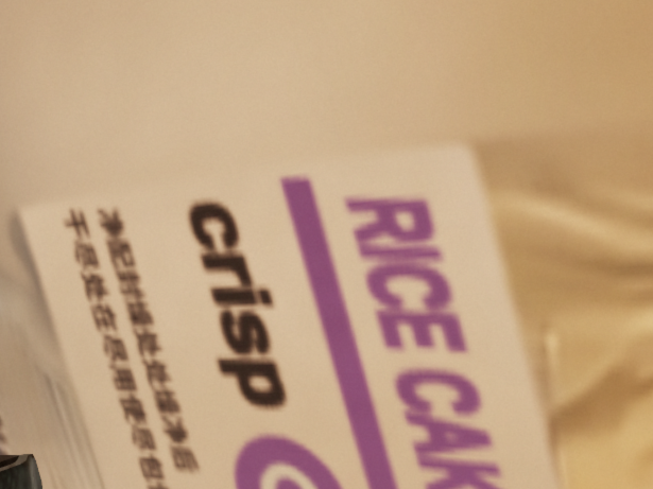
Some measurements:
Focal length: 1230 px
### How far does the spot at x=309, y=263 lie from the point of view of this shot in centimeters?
Its depth is about 30.2 cm.

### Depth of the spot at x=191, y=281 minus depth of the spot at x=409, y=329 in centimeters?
Depth difference is 5.0 cm.

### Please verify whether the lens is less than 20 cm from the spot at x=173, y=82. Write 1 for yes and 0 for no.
0

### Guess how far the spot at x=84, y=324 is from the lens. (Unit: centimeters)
Close to 37.1 cm.

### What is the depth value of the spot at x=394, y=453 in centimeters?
About 29.5 cm from the camera.

